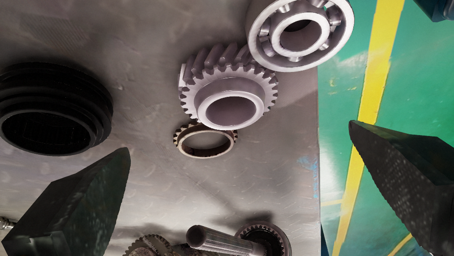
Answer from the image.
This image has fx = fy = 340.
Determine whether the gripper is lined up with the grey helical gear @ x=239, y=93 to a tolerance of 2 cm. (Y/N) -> Y
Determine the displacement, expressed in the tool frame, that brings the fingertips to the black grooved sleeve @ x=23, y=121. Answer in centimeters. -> left 12.8; down 1.9; forward 7.1
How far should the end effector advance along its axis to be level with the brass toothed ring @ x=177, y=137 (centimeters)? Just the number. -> 10.7
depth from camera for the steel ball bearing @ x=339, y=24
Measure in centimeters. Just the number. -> 16.6
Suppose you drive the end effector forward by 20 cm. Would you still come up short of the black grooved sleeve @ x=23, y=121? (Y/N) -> N
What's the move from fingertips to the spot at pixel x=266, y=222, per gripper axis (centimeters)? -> right 5.6; down 22.3; forward 23.5
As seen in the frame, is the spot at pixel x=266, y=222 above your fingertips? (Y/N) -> N
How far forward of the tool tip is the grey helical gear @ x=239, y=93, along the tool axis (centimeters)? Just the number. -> 4.4
